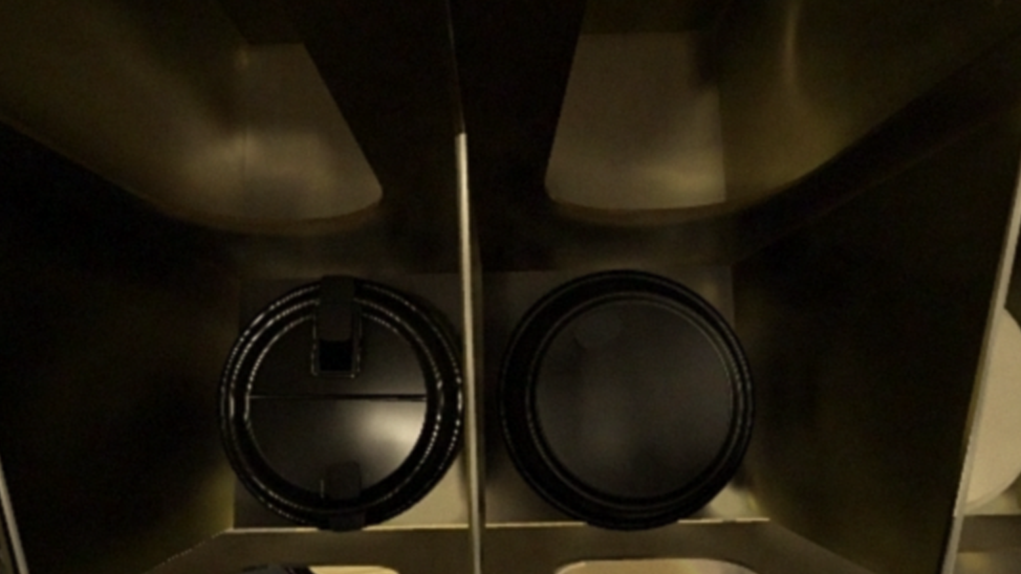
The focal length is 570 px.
Looking at the black lid at (586, 431), how wide is it? Use centimetres.

8.5 centimetres.

